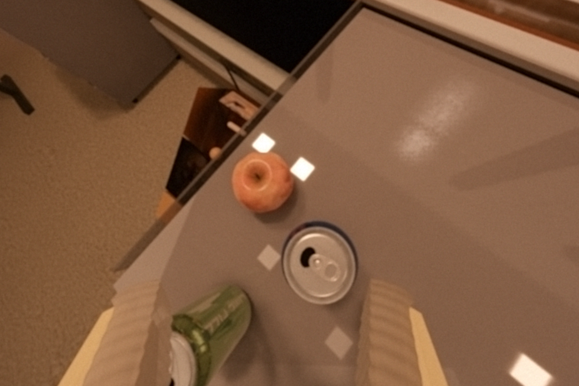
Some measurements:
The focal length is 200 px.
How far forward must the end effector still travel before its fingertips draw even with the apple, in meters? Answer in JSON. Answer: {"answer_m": 0.126}
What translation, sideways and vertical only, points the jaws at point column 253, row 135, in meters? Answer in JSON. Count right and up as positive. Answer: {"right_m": -0.042, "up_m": 0.024}
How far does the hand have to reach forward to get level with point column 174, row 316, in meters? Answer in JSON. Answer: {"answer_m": 0.021}
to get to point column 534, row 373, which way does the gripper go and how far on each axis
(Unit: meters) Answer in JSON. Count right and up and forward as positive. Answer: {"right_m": 0.267, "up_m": -0.166, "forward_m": 0.012}
